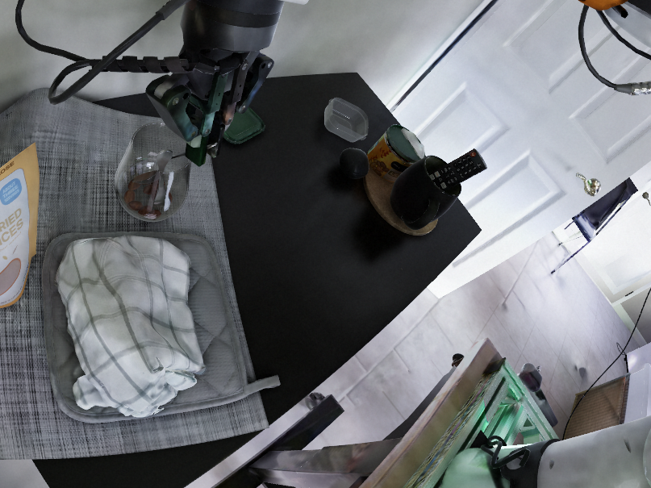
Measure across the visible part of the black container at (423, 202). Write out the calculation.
True size ≈ 10.3 cm
Edge pixels: (407, 167), (440, 216)
Apparent size = √((440 - 407)² + (216 - 167)²) = 59 px
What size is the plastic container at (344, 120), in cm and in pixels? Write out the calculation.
True size ≈ 9.4 cm
Edge pixels: (325, 109), (367, 131)
Apparent size = √((367 - 325)² + (131 - 109)²) = 47 px
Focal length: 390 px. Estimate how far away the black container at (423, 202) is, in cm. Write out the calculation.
Depth = focal length · true size / apparent size = 390 · 10.3 / 59 = 68.1 cm
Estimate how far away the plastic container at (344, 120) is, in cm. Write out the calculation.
Depth = focal length · true size / apparent size = 390 · 9.4 / 47 = 78.0 cm
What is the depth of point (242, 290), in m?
0.46
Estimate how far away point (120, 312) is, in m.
0.28
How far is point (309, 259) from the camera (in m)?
0.55
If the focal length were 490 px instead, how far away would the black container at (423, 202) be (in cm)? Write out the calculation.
Depth = focal length · true size / apparent size = 490 · 10.3 / 59 = 85.5 cm
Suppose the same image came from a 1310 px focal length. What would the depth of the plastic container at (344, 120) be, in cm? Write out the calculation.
Depth = focal length · true size / apparent size = 1310 · 9.4 / 47 = 262.0 cm
